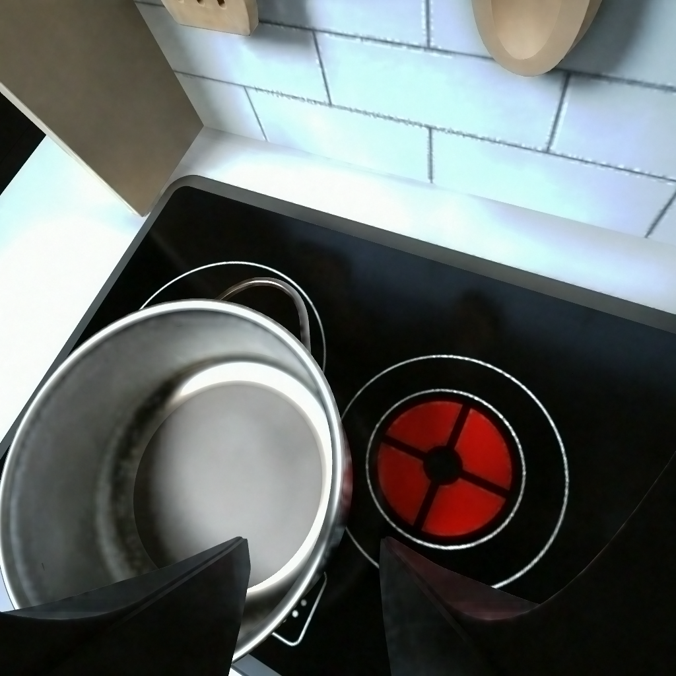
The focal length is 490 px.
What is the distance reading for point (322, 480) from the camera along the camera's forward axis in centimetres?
19.8

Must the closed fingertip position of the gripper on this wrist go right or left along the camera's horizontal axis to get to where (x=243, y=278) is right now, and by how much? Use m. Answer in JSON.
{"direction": "left", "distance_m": 0.041}

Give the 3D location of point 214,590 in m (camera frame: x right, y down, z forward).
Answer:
(-0.023, 0.047, 0.091)

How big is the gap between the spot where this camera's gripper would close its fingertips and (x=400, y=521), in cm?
7.3

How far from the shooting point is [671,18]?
5.34 inches

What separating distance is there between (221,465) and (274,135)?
177mm

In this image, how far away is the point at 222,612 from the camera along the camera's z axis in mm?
97

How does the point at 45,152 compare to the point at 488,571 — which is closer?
the point at 488,571

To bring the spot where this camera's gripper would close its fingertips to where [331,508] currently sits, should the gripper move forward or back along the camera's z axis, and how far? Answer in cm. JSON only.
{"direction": "forward", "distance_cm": 2.2}

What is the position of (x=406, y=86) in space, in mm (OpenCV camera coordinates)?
(28, -102, 199)

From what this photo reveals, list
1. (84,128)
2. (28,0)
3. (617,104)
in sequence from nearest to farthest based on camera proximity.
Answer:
(617,104) → (28,0) → (84,128)

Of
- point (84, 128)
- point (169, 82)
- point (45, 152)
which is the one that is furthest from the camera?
point (45, 152)

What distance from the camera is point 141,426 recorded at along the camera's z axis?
22.2 cm

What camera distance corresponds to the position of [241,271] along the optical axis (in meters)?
0.245

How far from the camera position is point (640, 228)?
0.209 metres

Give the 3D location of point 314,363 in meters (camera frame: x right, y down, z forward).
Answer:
(-0.008, 0.008, 0.162)

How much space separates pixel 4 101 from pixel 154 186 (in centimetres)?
135.4

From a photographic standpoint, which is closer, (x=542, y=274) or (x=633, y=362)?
(x=633, y=362)

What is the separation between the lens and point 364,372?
213 millimetres

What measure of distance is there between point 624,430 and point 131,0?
28.0 cm

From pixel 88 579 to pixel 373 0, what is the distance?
0.234 meters

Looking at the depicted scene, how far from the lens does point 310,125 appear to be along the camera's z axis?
0.248 metres

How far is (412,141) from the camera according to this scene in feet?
0.739

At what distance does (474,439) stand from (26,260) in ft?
0.866

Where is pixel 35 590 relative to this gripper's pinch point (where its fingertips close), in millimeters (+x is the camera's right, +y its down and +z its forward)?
(-92, 28, 36)

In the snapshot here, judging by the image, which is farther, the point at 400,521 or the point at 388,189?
the point at 388,189

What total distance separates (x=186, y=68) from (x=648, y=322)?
0.248 meters
